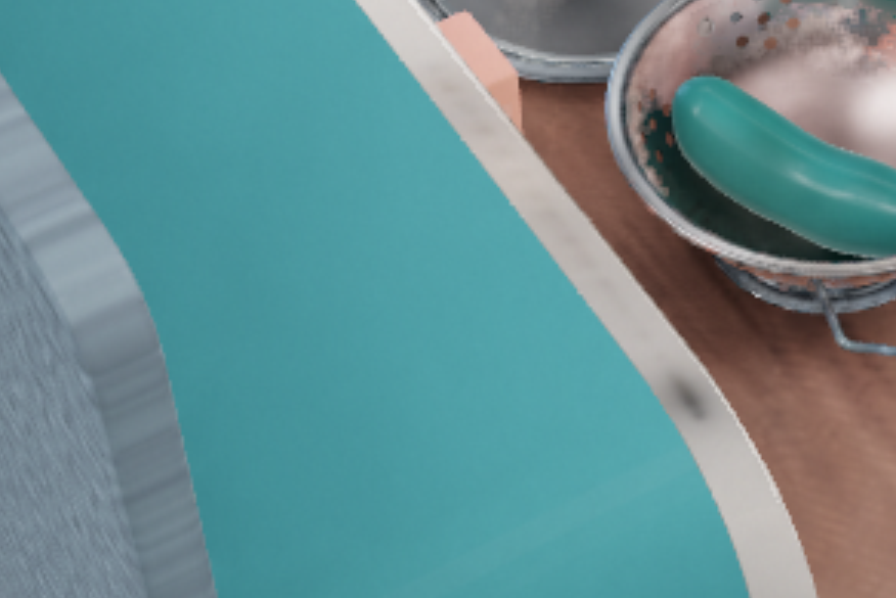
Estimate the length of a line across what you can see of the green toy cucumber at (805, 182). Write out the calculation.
Actual span ≈ 2.0 cm
Endpoints: (784, 226), (825, 144)
Span in the image = √((825 - 784)² + (226 - 144)²) = 92 px
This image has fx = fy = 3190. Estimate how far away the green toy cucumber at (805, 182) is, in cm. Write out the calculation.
Depth = focal length × actual span / span in the image = 3190 × 2.0 / 92 = 69.3 cm
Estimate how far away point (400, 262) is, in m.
0.54
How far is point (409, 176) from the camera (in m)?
0.55
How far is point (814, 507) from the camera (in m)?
0.69
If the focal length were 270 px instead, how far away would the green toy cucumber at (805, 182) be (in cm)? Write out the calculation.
Depth = focal length × actual span / span in the image = 270 × 2.0 / 92 = 5.9 cm
